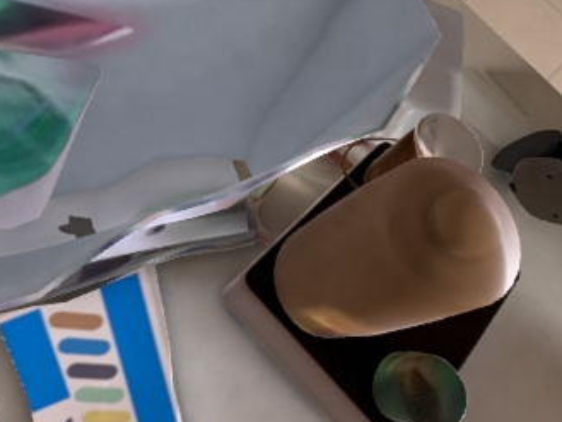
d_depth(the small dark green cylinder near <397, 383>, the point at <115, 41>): 7.9 cm
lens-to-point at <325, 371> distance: 24.6 cm
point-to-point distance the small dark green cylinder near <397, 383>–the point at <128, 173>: 19.8 cm
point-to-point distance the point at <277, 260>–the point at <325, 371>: 6.7 cm
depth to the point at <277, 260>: 24.9 cm
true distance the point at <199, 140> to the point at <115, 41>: 10.6 cm
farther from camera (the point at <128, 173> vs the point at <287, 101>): the point at <128, 173>
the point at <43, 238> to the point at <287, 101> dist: 17.8 cm
